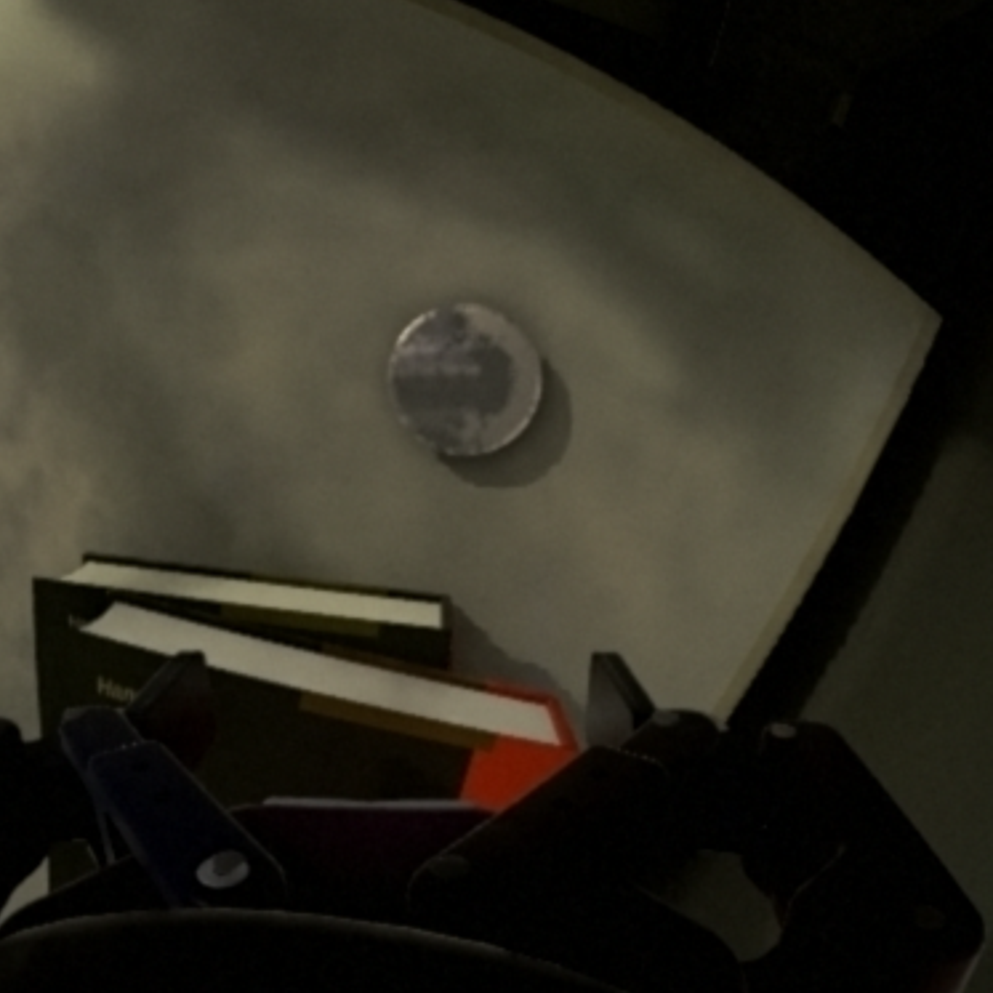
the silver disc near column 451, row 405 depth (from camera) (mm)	291
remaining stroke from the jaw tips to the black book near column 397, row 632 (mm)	68
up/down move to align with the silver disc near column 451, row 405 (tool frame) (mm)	up: 58
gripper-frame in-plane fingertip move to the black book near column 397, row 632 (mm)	left: 4, down: 13
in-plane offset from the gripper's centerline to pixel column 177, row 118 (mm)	left: 110, up: 198
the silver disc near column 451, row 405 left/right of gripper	right
